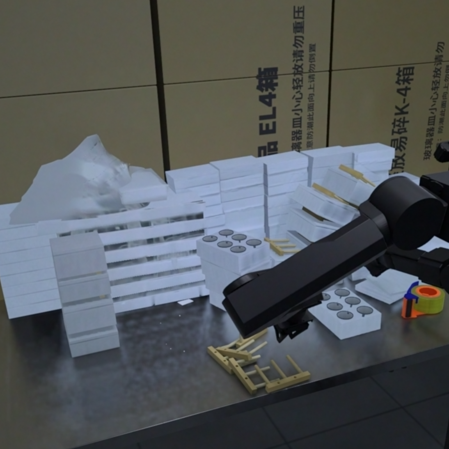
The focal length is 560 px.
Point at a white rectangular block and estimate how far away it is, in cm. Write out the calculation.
Pixel: (339, 212)
Endpoints: (296, 188), (352, 218)
Size in pixels = √((352 − 296)² + (218 − 188)²) = 64 px
Physical size ≈ 24.2 cm
Depth = focal length × physical size / size in pixels = 560 × 24.2 / 64 = 211.8 cm
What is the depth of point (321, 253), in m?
1.092
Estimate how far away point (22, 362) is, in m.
1.686
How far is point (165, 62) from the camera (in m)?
1.958
